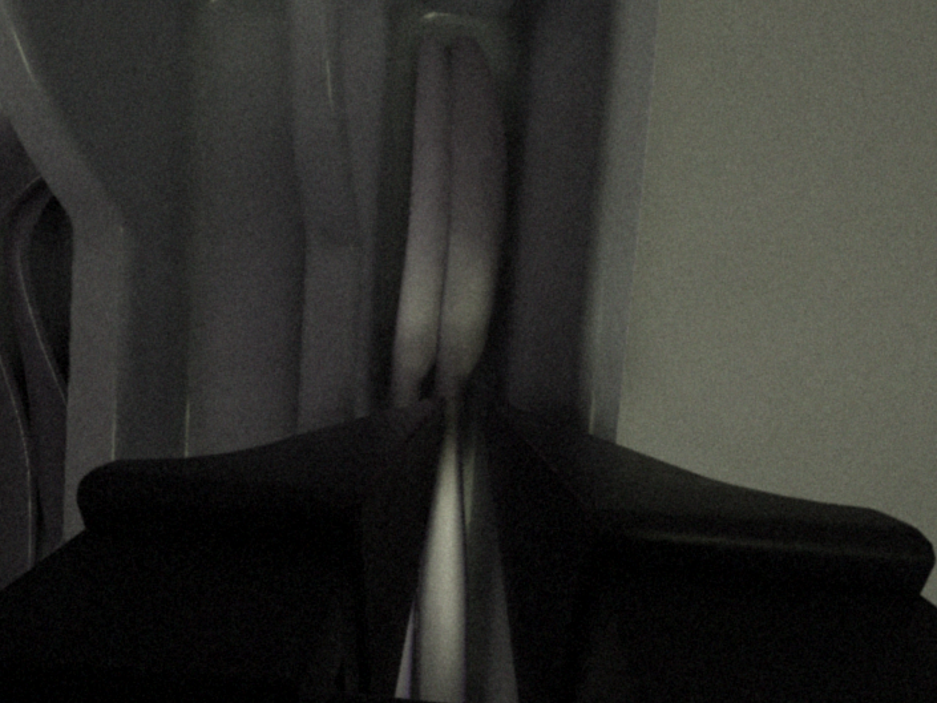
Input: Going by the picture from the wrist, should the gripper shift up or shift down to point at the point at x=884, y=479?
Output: Down, in the image.
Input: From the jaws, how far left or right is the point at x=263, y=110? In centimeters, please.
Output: That's 6.9 cm left.
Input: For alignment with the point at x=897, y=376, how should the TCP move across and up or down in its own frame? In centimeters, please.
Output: Correction is 15.8 cm right and 0.3 cm up.
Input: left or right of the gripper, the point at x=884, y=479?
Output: Right, as far as I can tell.
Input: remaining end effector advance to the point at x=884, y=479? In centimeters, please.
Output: 2.8 cm along the approach axis.
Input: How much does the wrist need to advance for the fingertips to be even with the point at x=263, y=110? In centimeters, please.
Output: About 3.6 cm.
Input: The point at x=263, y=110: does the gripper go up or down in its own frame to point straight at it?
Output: Go up.
